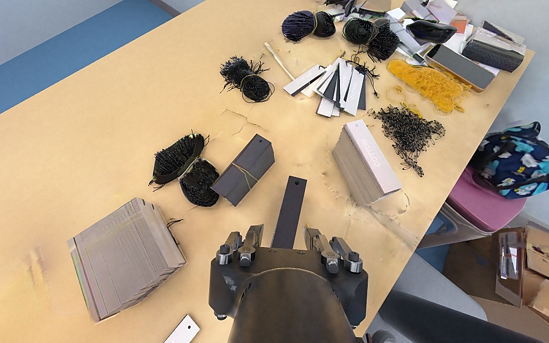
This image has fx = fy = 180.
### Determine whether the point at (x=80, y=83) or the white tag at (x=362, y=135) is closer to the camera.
white tag at (x=362, y=135)

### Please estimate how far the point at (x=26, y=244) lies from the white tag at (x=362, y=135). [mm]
640

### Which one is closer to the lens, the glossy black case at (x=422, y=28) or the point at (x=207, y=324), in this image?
point at (x=207, y=324)

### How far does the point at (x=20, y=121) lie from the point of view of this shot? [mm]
449

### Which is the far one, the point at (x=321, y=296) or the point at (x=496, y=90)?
point at (x=496, y=90)

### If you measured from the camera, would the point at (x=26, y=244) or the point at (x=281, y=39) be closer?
point at (x=26, y=244)

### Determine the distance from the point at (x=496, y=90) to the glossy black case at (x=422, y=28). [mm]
248

